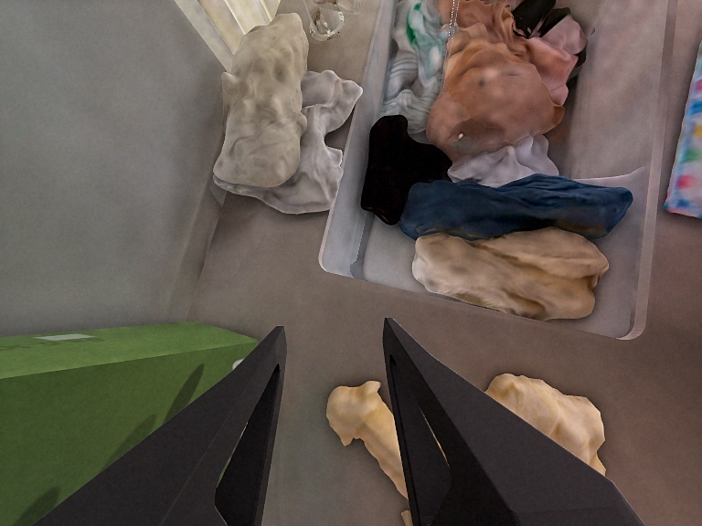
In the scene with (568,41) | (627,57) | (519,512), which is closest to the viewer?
(519,512)

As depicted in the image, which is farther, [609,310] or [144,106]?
[609,310]

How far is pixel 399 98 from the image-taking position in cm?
40.9

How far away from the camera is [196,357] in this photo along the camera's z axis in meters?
0.21

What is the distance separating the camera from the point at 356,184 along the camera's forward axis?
396 mm

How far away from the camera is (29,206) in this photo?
0.584ft

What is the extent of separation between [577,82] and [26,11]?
63.8cm

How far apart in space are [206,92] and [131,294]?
0.756 feet

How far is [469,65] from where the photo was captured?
38.0 centimetres

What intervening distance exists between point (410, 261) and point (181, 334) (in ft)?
0.98

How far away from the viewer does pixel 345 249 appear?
1.331ft

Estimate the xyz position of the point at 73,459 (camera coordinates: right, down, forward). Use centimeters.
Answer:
(-15.0, 10.7, 14.0)

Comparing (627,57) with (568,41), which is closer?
(627,57)

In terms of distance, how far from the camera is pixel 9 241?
6.80 inches

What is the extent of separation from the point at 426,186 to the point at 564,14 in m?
0.37

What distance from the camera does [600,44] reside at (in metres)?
0.40

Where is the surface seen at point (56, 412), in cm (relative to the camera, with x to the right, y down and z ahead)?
(-15.0, 7.6, 13.1)
